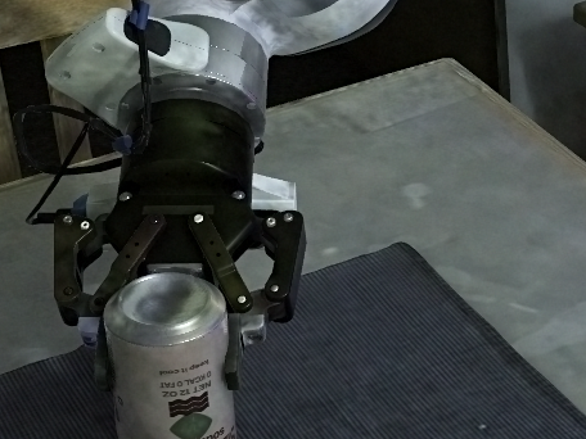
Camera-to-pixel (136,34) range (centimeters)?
Looks like 100.5 centimeters.
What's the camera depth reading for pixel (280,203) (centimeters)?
109.3 centimeters.
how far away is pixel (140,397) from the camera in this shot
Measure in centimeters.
Roughly 93.9 centimeters from the viewpoint.
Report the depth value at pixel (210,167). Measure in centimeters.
Roughly 99.7 centimeters.
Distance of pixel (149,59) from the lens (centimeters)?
Looks like 100.9 centimeters.
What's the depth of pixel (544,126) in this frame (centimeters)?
Pixel (544,126) sits about 249.4 centimeters away.
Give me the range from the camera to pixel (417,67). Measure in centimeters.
Maybe 143.5 centimeters.
